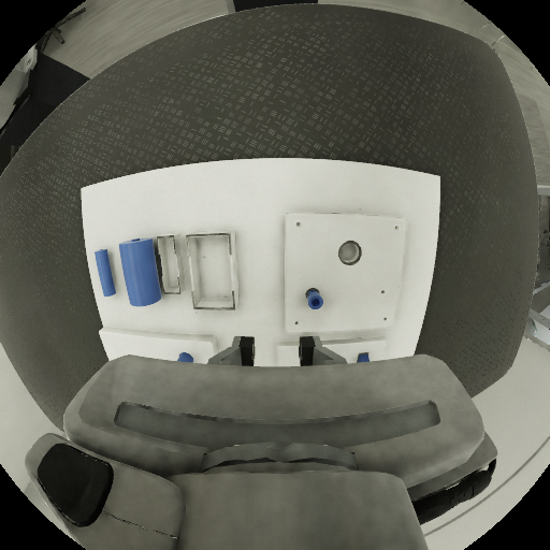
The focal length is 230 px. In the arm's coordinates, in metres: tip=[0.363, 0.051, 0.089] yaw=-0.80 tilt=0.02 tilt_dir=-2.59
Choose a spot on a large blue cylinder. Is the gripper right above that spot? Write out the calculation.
Large blue cylinder: at (134, 274)
Going straight down, the gripper lands at: (276, 313)
Offset right in the picture ≈ -0.122 m
Offset up in the picture ≈ 0.048 m
Picture right, in the arm's axes = (cos(yaw), sin(yaw)) = (cos(-0.80), sin(-0.80)) = (0.697, -0.717)
Picture up, in the arm's axes = (-sin(yaw), cos(yaw)) = (0.717, 0.697)
Move = offset right × picture right + offset up × picture up = -0.122 × (0.697, -0.717) + 0.048 × (0.717, 0.697) = (-0.051, 0.121) m
Target = tip + move = (0.363, 0.051) + (-0.051, 0.121) = (0.312, 0.172) m
Distance to move = √((-0.051)² + 0.121²) = 0.131 m
Lined up (within 0.02 m)? 0.131 ≥ 0.02, so no
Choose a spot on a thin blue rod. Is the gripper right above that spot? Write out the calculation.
Thin blue rod: at (102, 262)
Going straight down, the gripper lands at: (276, 313)
Offset right in the picture ≈ -0.178 m
Offset up in the picture ≈ 0.055 m
Picture right, in the arm's axes = (cos(yaw), sin(yaw)) = (cos(-0.80), sin(-0.80)) = (0.697, -0.717)
Picture up, in the arm's axes = (-sin(yaw), cos(yaw)) = (0.717, 0.697)
Move = offset right × picture right + offset up × picture up = -0.178 × (0.697, -0.717) + 0.055 × (0.717, 0.697) = (-0.085, 0.166) m
Target = tip + move = (0.363, 0.051) + (-0.085, 0.166) = (0.278, 0.217) m
Distance to move = √((-0.085)² + 0.166²) = 0.186 m
Lined up (within 0.02 m)? 0.186 ≥ 0.02, so no
